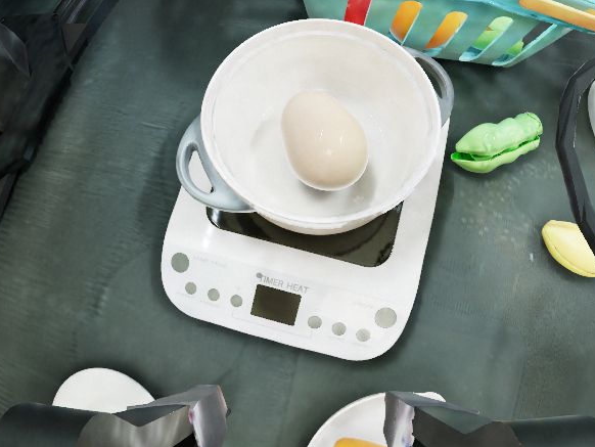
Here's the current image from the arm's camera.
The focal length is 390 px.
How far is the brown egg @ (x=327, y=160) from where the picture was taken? Approx. 0.187 metres.
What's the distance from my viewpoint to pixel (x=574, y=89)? Approx. 0.083 metres.
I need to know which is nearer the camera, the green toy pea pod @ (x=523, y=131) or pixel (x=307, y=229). Pixel (x=307, y=229).
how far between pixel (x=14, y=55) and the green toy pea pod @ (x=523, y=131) Approx. 0.411 metres.
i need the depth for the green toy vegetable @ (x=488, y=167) Approx. 0.248 metres.
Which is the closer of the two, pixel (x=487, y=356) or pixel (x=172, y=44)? Pixel (x=487, y=356).
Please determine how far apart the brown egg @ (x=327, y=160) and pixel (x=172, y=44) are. Approx. 0.208 metres.
